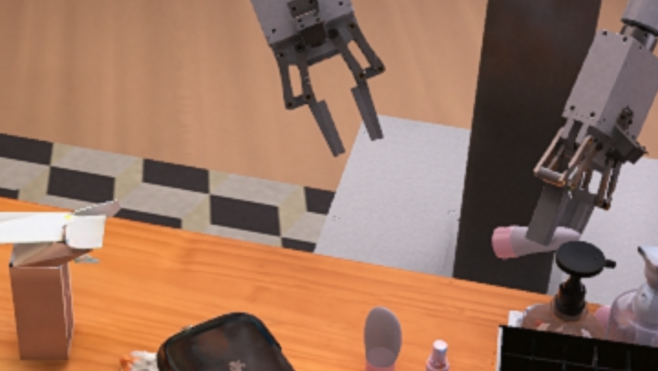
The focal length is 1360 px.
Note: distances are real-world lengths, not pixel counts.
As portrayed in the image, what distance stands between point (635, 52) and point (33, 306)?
25.13 inches

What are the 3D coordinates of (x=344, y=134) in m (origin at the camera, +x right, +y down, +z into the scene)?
(0.035, -0.115, 3.049)

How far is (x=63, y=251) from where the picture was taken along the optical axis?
1.304 meters

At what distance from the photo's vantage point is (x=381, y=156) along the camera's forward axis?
2255 mm

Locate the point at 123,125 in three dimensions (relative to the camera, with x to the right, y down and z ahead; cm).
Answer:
(-46.2, -13.5, 303.9)

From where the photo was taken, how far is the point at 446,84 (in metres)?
3.231

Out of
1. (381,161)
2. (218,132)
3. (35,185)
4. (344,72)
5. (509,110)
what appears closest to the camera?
(509,110)

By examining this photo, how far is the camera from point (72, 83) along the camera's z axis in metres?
3.166

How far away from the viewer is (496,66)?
175.8 centimetres

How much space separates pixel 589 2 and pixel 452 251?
20.11 inches

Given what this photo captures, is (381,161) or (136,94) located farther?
(136,94)

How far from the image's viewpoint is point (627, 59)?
51.22 inches

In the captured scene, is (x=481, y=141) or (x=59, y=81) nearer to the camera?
(x=481, y=141)

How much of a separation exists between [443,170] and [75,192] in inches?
36.70

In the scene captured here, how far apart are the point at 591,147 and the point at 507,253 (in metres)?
0.136

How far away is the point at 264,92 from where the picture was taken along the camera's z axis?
10.405 feet

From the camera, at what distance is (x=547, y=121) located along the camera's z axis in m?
1.790
